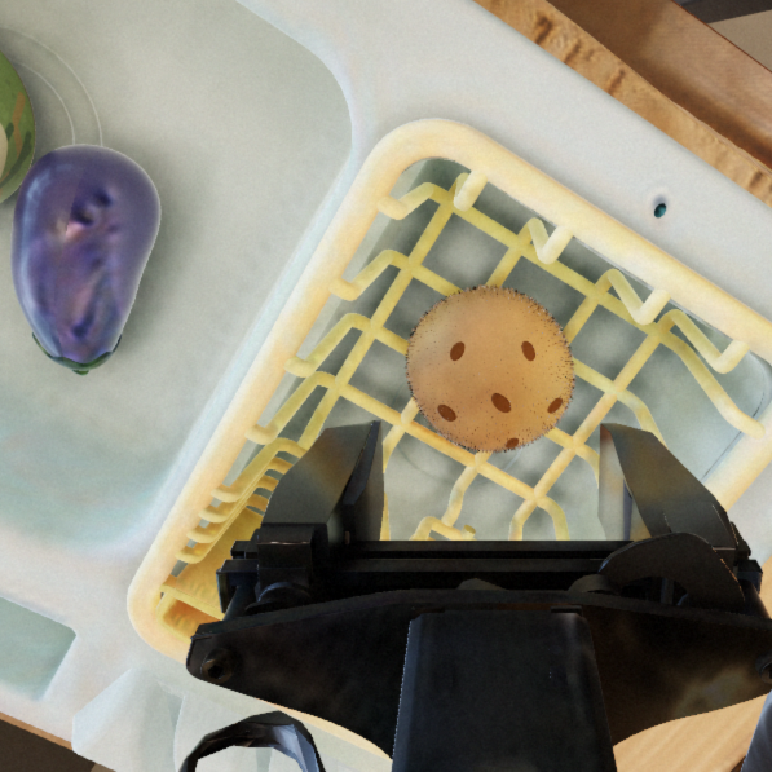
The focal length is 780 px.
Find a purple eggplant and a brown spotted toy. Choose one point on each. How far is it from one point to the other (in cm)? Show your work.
Purple eggplant: pixel (88, 264), depth ≈ 22.2 cm
Brown spotted toy: pixel (515, 354), depth ≈ 22.8 cm
Gap in the image plane ≈ 12.5 cm
Depth gap = 22.8 - 22.2 = 0.6 cm
Total distance = √(gap in the image plane² + depth gap²) = √(12.5² + 0.6²) = 12.5 cm
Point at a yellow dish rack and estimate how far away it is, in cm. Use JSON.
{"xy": [347, 230], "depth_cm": 18.9}
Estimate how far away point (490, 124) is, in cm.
18.8
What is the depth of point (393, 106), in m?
0.187
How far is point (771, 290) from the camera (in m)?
0.203
